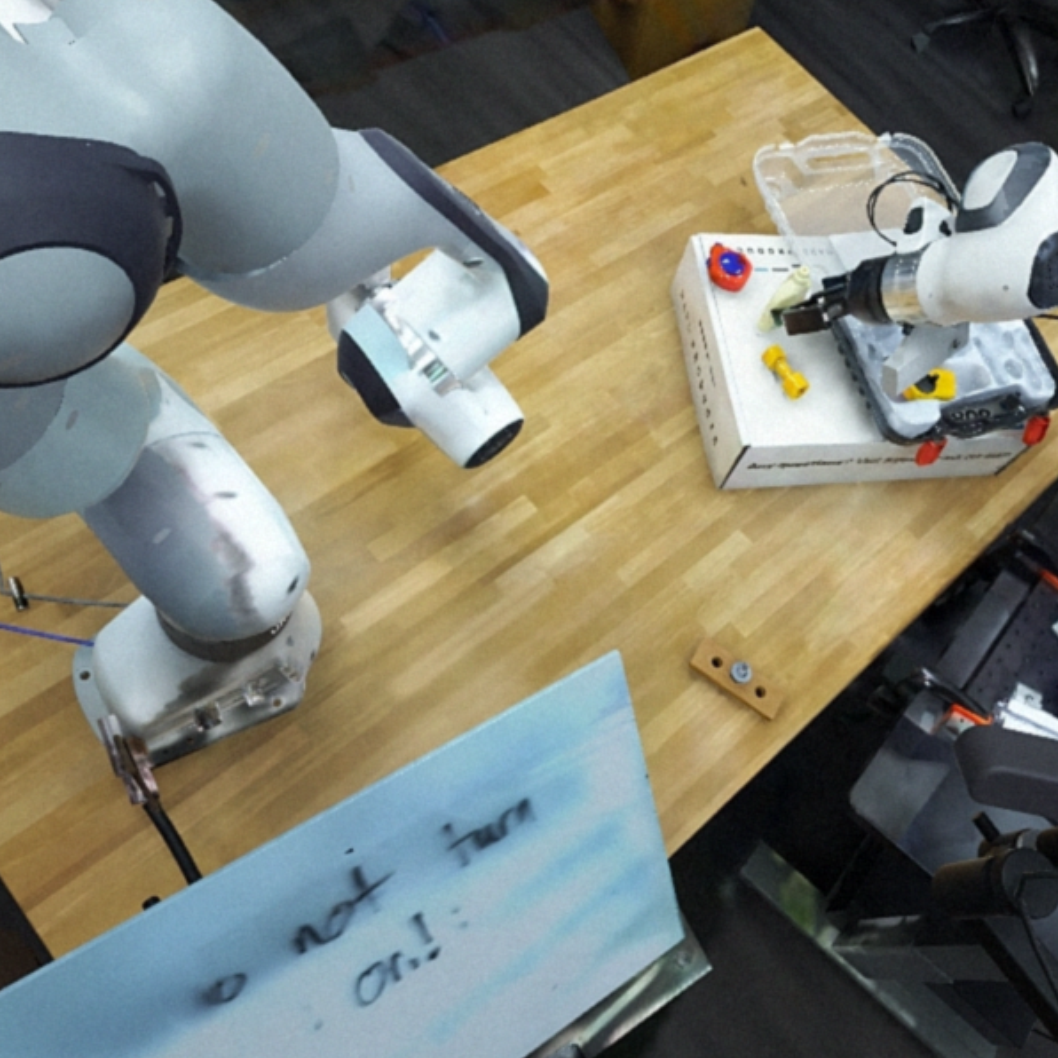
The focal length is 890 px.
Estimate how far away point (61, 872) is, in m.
0.815
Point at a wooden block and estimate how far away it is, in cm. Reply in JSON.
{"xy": [710, 673], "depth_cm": 101.3}
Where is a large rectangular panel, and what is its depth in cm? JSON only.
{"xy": [366, 968], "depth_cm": 54.1}
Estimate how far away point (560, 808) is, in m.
0.585
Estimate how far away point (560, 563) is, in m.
1.055
